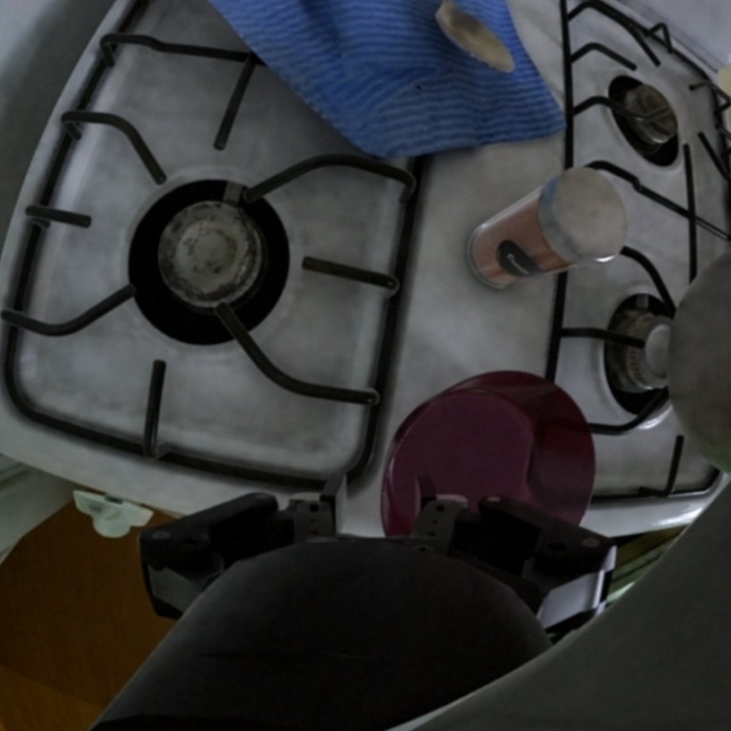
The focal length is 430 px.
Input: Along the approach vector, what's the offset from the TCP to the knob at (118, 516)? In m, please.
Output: 0.029
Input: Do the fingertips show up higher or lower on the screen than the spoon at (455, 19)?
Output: lower
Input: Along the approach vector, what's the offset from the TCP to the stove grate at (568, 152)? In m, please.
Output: 0.066
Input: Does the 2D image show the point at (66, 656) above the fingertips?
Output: no
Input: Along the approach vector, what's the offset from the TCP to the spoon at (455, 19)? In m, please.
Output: 0.007
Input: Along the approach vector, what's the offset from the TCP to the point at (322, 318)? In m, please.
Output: 0.051
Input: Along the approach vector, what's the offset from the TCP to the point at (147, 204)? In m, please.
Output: 0.022
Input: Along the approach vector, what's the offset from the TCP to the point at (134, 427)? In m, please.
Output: 0.014
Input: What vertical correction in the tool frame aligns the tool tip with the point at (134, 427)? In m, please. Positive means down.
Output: -0.022
